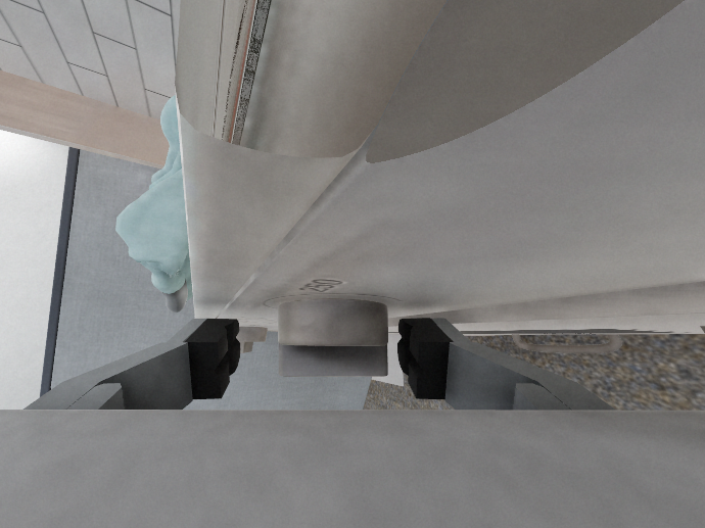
<question>Which way is pixel (58,136), left or right of the gripper jaws?</question>
<answer>left</answer>
<question>In the gripper's frame, what is the left/right and up/down move toward pixel (160,17)? Give it in cm.</question>
<answer>15.0 left / 22.1 up</answer>
<question>I want to know how far pixel (160,17) is from the camera. Give it in cm.</question>
<answer>22.9</answer>
<question>What vertical correction in the tool frame aligns the tool tip with pixel (58,136)? Give it in cm.</question>
<answer>12.3 up</answer>
<question>Is pixel (58,136) still farther away than 10 centimetres along the line the tool tip is pointing?</question>
<answer>yep</answer>
